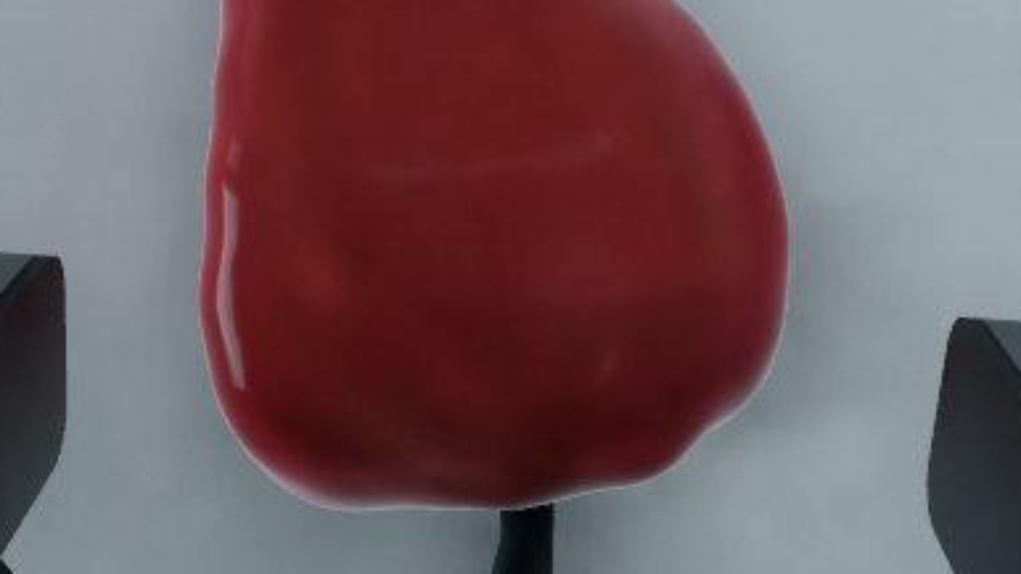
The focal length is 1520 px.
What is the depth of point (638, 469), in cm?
15.1
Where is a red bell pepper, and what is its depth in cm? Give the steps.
Pixel: (421, 160)
Endpoints: (219, 6), (695, 442)
Size in pixels = √((695 − 219)² + (442 − 6)²) = 646 px
Actual size ≈ 6.9 cm
Depth = focal length × actual size / size in pixels = 1520 × 6.9 / 646 = 16.2 cm
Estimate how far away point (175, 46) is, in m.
0.21
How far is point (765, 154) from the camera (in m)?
0.16
